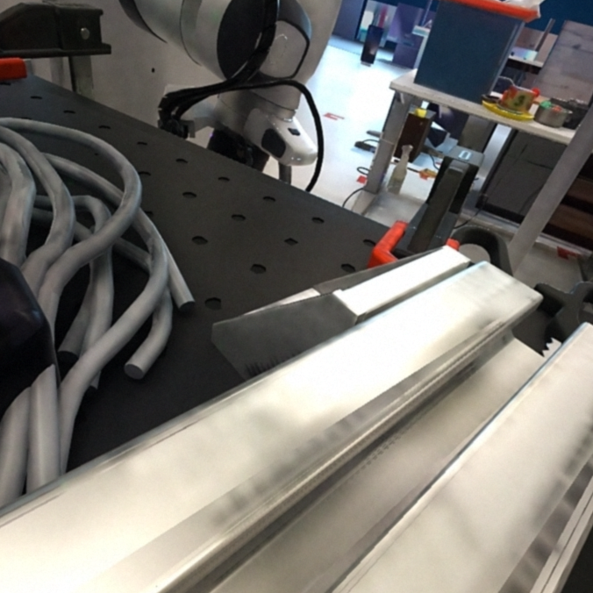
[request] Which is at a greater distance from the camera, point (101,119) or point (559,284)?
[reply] Point (559,284).
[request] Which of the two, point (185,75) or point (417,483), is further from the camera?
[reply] Point (185,75).
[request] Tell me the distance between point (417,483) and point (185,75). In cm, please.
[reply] 65.3 centimeters.
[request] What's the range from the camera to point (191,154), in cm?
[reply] 21.0 centimeters.
